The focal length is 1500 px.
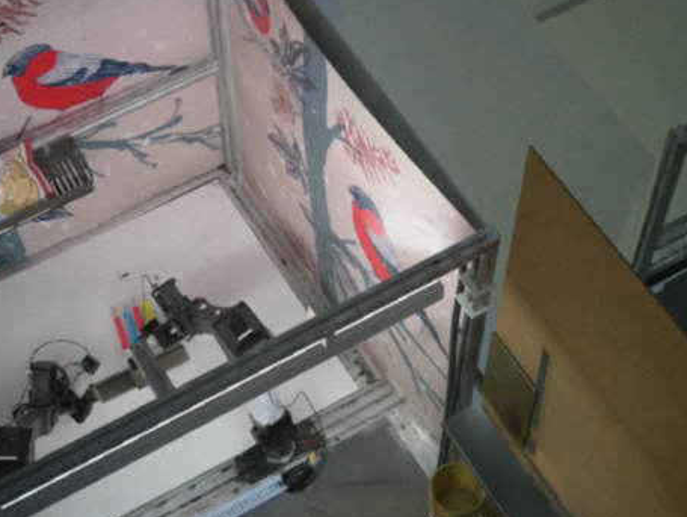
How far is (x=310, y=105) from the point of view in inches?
119.70

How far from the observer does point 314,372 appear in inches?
138.60

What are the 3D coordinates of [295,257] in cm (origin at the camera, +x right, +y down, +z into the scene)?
(-12.0, -0.2, 375.0)

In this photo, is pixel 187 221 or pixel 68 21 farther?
pixel 187 221

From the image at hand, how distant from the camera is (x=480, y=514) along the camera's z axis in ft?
10.928

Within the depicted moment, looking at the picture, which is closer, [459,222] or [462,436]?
[459,222]

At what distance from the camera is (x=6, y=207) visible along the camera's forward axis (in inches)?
130.08

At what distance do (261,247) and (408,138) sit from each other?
3.356 ft

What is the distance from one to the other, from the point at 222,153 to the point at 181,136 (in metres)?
0.166

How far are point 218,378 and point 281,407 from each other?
87.5cm

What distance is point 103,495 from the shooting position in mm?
3352

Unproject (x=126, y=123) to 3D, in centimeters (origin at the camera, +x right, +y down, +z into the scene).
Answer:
(-51.3, -31.9, 354.3)

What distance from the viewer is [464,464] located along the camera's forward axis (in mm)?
3227

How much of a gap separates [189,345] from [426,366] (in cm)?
64.7

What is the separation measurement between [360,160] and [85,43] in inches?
28.87

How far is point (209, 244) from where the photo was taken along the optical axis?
370.9 centimetres

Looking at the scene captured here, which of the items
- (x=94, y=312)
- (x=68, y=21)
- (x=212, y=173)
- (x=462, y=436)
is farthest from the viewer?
(x=212, y=173)

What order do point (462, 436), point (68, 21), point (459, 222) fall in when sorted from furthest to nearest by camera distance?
point (68, 21) → point (462, 436) → point (459, 222)

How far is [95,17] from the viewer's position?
10.580ft

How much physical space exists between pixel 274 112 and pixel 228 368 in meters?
1.028

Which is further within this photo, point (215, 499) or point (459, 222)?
point (215, 499)

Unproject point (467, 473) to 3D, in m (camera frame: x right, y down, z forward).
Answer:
(0.268, 0.465, 3.255)

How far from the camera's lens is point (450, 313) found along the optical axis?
2.933 meters
